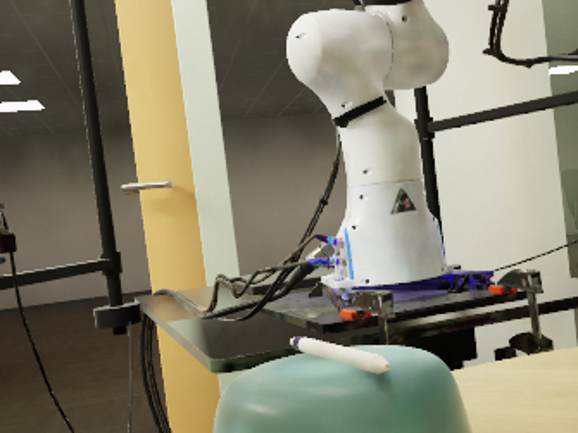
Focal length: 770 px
| estimated depth of the white pen @ 375,364 | 16.8 inches. |
| the spot at 368,256 depth estimate | 42.1 inches. |
| the spot at 409,332 vs the spot at 499,371 nearer camera | The spot at 499,371. |
| distance camera to the spot at 152,85 | 83.2 inches. |
